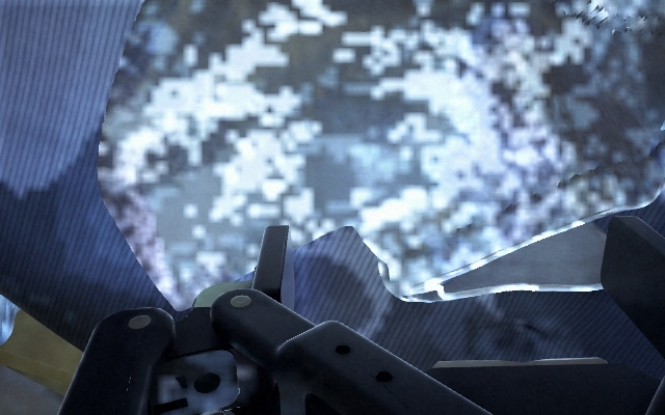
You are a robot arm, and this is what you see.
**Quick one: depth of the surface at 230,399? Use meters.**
The camera is 0.113 meters from the surface at 230,399.

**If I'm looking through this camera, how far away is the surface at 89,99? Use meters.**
The depth is 0.249 meters.

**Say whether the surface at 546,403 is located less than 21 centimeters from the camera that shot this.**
yes

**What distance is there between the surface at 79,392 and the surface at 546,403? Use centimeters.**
Roughly 7.1 centimeters in a straight line.

